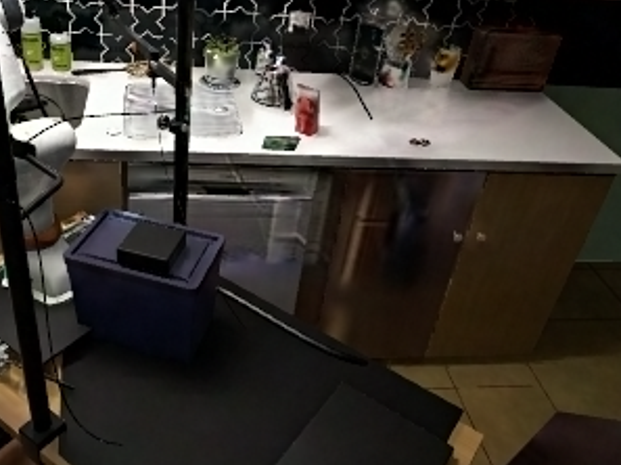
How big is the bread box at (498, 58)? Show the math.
Real span ≈ 33.5 cm
Opposite edges: (466, 57), (553, 61)
Span in the image = √((553 − 466)² + (61 − 57)²) = 87 px
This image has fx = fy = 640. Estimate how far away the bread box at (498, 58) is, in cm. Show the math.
Distance = focal length × real span / span in the image = 640 × 33.5 / 87 = 246.4 cm
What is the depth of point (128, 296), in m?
1.34
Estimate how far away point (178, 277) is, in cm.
130.7
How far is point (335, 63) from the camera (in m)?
2.43
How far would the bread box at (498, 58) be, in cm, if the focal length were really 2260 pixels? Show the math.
Distance = focal length × real span / span in the image = 2260 × 33.5 / 87 = 870.2 cm
